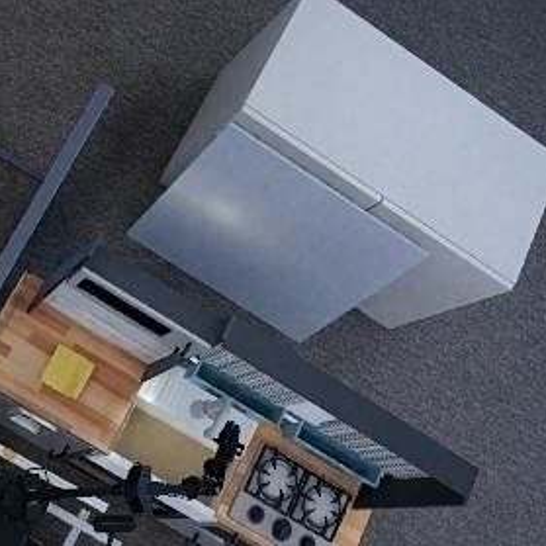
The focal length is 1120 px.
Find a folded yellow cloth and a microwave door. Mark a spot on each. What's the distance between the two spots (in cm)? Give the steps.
Folded yellow cloth: at (65, 372), depth ≈ 271.3 cm
Microwave door: at (141, 312), depth ≈ 236.1 cm
Difference across the image ≈ 28.2 cm
Depth difference = 271.3 − 236.1 = 35.2 cm
Distance = √(difference across the image² + depth difference²) = √(28.2² + 35.2²) = 45.1 cm
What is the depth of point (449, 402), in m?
3.706
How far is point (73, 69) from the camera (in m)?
3.516
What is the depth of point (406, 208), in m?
2.983
